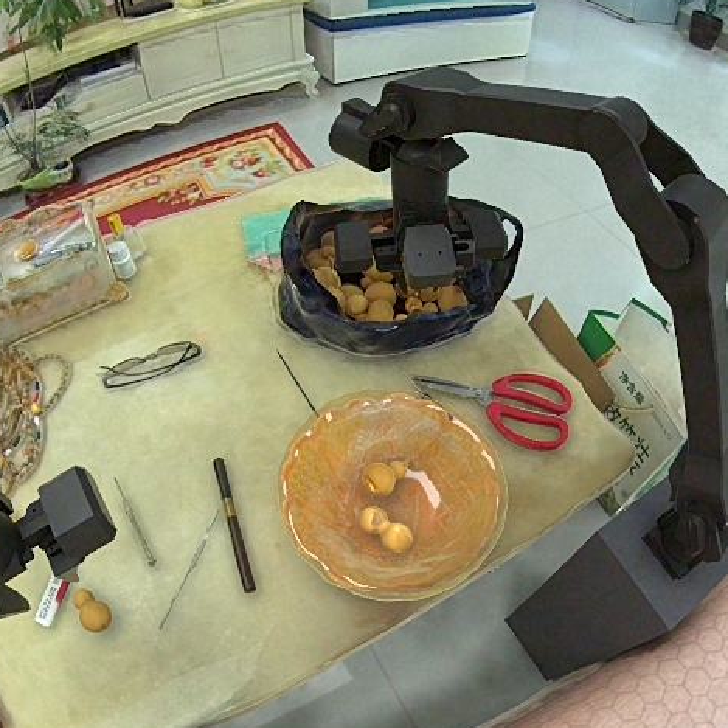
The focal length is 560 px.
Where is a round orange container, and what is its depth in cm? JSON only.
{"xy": [471, 514], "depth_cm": 52.8}
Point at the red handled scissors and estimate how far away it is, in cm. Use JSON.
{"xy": [508, 412], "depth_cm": 62.9}
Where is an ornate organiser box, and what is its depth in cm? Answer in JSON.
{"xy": [5, 314], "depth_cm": 66.8}
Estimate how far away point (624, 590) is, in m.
0.543
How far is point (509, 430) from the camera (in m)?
0.615
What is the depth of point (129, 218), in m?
1.612
